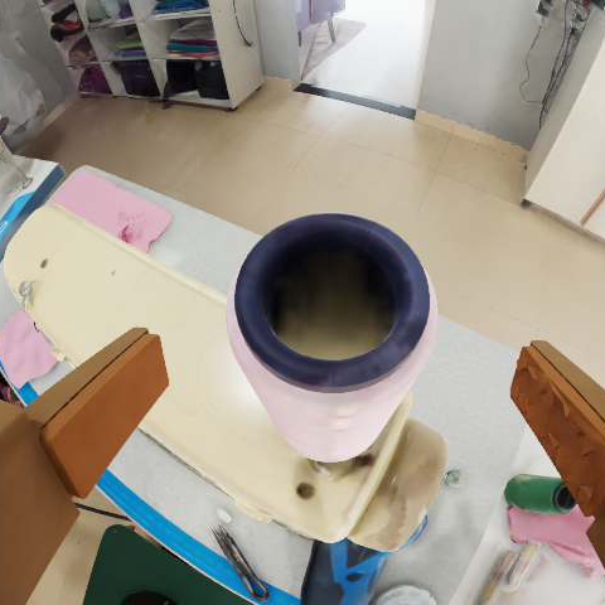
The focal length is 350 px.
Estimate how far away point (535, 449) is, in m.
0.380
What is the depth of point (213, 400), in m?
0.157
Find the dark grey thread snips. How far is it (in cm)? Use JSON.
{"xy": [227, 546], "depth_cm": 29.0}
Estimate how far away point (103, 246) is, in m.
0.197
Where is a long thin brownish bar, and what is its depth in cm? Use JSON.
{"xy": [503, 567], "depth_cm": 30.5}
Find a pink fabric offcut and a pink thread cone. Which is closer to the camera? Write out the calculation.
Pink fabric offcut: pixel (29, 349), depth ≈ 37.2 cm
Pink thread cone: pixel (333, 343), depth ≈ 12.9 cm
Compare the depths: 12.9 < 37.2
Closer: pink thread cone
